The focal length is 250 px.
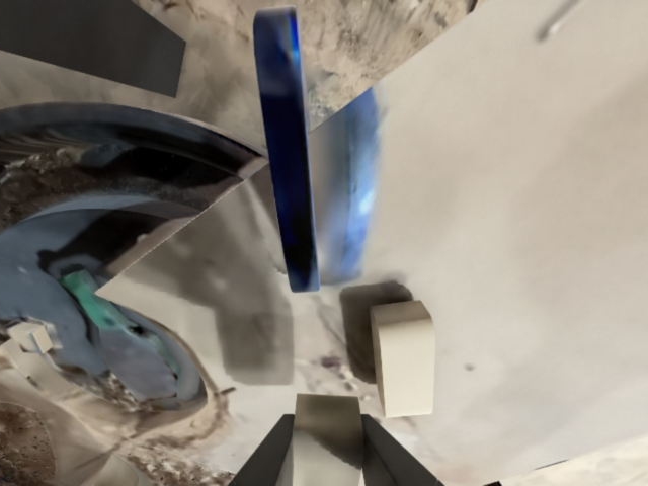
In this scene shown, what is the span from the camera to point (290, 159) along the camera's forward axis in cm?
7.7

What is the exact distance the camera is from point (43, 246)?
119mm

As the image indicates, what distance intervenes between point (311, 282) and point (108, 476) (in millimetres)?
204

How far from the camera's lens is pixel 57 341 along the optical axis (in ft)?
0.469

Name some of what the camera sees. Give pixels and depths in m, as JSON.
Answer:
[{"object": "pale wood block", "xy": [407, 362], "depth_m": 0.114}]

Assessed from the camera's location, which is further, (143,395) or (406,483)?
(143,395)

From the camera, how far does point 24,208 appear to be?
0.125 m

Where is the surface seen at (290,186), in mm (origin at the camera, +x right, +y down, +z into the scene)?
(-11, -18, 80)

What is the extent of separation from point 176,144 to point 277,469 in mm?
123

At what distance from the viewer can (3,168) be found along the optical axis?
0.119 metres

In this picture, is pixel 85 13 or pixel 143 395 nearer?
pixel 143 395

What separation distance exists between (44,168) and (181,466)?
0.686ft

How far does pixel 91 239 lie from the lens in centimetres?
11.9

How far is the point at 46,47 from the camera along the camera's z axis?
33.1 cm

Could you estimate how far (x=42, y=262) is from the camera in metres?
0.123

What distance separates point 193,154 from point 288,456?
0.393 feet

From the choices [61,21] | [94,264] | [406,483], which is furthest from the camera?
[61,21]

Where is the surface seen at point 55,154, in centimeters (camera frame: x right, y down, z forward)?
(-13.5, -4.4, 11.8)
